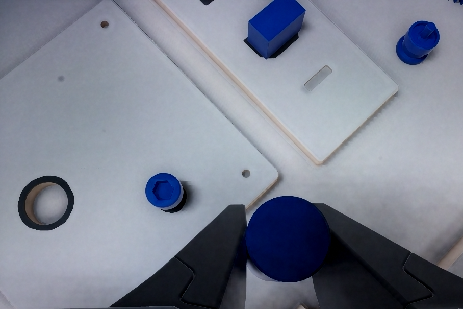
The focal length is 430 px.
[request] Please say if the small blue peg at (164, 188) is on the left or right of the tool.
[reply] left
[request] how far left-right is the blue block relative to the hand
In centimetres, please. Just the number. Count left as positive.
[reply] -1
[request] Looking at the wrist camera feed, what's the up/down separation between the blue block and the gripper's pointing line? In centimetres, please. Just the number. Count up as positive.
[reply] 5
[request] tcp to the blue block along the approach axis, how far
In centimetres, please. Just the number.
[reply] 9
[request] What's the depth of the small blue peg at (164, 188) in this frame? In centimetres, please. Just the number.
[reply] 16
